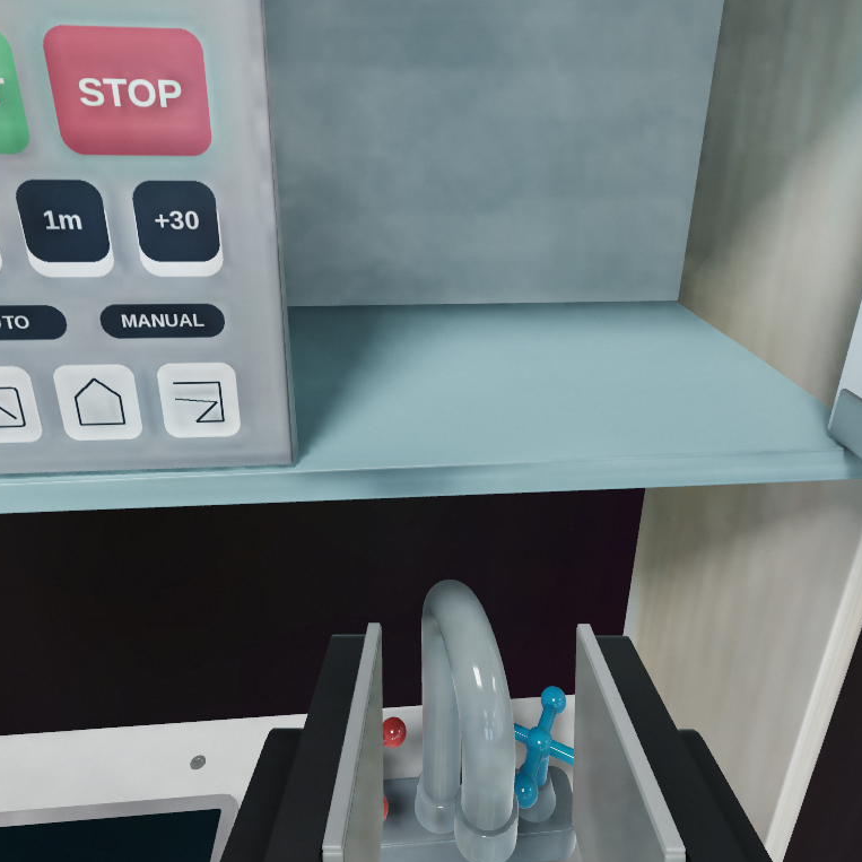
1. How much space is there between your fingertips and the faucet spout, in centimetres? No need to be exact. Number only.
11
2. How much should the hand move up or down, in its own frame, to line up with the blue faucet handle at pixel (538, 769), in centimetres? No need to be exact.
down by 16
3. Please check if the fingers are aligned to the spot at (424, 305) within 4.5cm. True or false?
False
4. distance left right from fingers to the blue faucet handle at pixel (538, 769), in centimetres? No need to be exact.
right by 4
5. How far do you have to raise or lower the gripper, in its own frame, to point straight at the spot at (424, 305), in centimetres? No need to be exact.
up by 6
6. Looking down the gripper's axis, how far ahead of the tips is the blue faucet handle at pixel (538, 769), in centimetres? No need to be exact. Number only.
17
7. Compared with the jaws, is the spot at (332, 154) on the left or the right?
left
